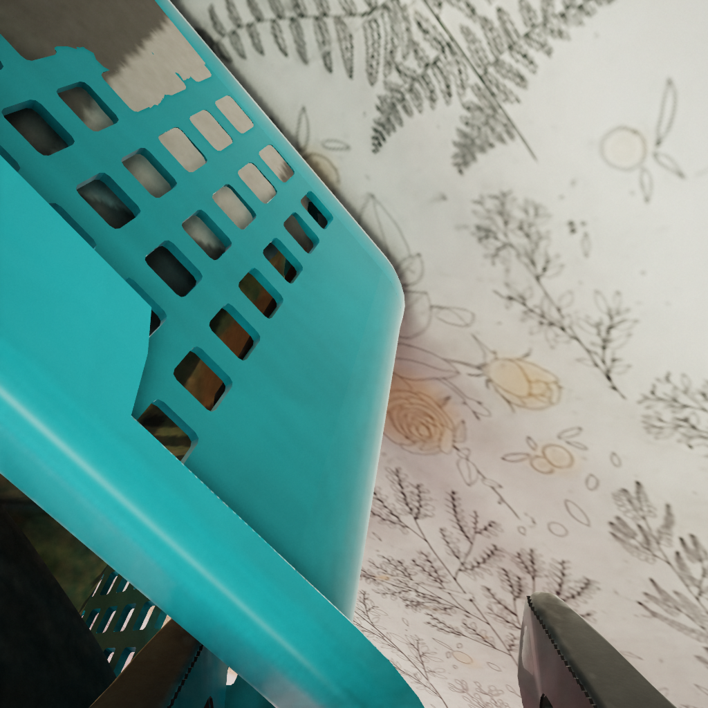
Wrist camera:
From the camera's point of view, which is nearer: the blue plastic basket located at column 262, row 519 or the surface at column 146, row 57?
the blue plastic basket located at column 262, row 519

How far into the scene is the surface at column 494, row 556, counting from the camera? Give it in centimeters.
about 22.3 centimeters

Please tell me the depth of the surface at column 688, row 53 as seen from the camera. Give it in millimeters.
about 109 millimeters

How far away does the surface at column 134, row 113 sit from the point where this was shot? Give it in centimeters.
about 10.8 centimeters

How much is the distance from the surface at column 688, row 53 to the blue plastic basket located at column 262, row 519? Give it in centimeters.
about 10.0 centimeters

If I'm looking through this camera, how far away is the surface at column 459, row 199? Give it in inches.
about 5.7 inches

